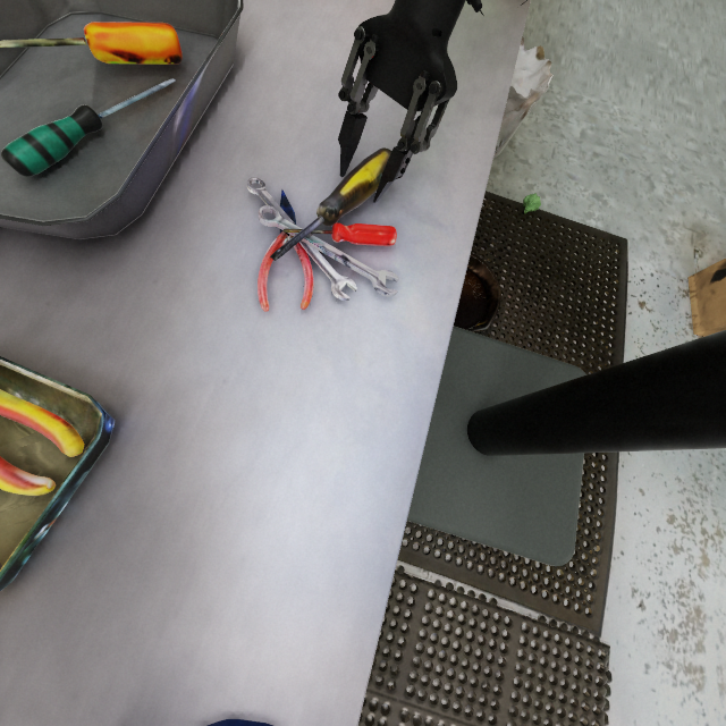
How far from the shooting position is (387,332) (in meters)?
0.35

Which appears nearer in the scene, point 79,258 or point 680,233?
point 79,258

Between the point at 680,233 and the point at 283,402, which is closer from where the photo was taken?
the point at 283,402

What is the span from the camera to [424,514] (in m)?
0.88

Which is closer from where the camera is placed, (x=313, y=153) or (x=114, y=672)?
(x=114, y=672)

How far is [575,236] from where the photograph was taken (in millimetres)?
1515

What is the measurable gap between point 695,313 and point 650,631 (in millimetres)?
1237

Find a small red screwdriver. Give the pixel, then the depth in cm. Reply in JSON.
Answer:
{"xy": [385, 235], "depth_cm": 35.5}

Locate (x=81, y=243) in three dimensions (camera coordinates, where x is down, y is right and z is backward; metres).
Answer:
(-0.117, -0.276, -0.337)

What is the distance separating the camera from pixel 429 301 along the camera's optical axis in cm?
36.3

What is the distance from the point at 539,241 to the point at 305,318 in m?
1.49

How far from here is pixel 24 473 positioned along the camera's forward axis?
263 mm

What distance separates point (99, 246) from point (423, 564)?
115.7 centimetres

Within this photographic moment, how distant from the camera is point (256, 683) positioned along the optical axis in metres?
0.26

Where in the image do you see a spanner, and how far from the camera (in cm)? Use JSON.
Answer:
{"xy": [362, 270], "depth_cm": 34.9}

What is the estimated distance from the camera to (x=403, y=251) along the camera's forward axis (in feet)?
1.24

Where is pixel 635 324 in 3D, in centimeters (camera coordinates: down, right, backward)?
(-15.9, 114.1, -143.8)

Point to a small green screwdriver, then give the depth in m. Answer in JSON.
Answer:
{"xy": [24, 152], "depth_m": 0.323}

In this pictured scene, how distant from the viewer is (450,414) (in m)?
0.96

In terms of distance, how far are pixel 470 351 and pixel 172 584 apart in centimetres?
90.6

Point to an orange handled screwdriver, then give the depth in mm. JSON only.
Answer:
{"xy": [140, 42], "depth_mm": 367}
